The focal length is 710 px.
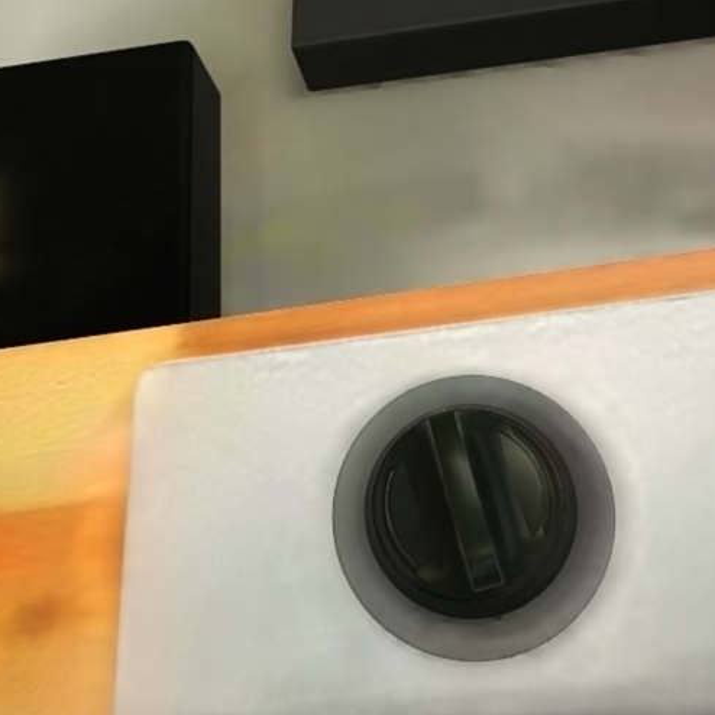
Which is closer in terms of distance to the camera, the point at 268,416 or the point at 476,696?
the point at 476,696

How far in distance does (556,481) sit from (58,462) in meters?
0.109

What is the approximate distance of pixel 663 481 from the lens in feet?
0.386

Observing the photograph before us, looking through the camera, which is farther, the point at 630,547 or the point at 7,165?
the point at 7,165

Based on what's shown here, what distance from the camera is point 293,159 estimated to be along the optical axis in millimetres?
896

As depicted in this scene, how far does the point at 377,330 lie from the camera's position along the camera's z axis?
0.510 feet

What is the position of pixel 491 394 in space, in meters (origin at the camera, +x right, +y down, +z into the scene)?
(0.025, 0.007, 0.128)

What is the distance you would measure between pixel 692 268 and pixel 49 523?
5.78 inches

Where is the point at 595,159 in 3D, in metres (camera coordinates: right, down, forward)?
(0.279, -0.231, 0.807)

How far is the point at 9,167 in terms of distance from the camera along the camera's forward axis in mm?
850

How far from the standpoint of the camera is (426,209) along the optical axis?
2.726 feet

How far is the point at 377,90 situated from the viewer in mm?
908

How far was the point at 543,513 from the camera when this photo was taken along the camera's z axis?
0.108 meters

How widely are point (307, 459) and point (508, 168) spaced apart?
759 millimetres

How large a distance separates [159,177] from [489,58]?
423 mm

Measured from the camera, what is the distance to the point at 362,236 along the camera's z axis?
2.742 feet

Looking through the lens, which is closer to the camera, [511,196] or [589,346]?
[589,346]

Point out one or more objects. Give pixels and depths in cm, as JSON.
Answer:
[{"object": "stove knob", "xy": [485, 478], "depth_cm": 10.9}]
